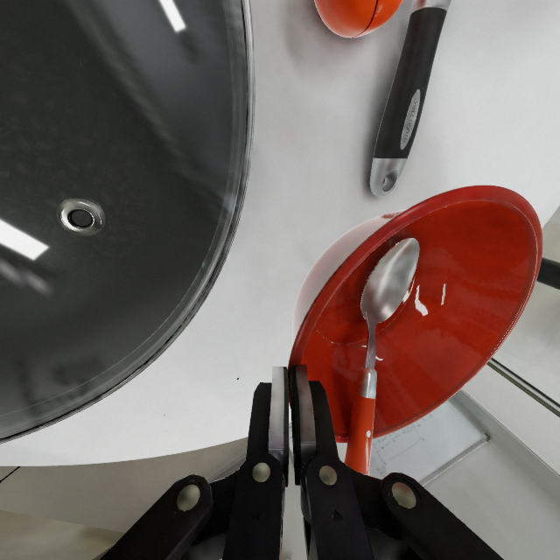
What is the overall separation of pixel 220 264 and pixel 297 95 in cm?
16.3

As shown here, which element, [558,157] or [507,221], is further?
[558,157]

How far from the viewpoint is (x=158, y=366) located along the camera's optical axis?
0.822ft

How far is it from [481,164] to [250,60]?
0.985 feet

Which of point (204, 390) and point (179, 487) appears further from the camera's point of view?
point (204, 390)

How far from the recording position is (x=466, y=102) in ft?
0.74

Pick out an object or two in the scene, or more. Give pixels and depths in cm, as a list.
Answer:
- red-handled spoon [381, 304]: 18.1 cm
- black serving spoon [384, 158]: 20.6 cm

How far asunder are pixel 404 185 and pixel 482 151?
0.09m

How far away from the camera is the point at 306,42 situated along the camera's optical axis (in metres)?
0.17

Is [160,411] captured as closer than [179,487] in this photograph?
No

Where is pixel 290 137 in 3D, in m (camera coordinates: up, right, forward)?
(0.110, 0.008, 0.194)

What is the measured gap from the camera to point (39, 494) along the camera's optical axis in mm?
1247

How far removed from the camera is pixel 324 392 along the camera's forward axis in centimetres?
9.9

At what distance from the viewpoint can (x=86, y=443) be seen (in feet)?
0.87

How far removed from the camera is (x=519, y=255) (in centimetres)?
14.2

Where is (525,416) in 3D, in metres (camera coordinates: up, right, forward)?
(-0.544, 0.976, 0.995)

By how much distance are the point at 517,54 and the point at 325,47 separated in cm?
18.6

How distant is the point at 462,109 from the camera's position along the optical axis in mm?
228
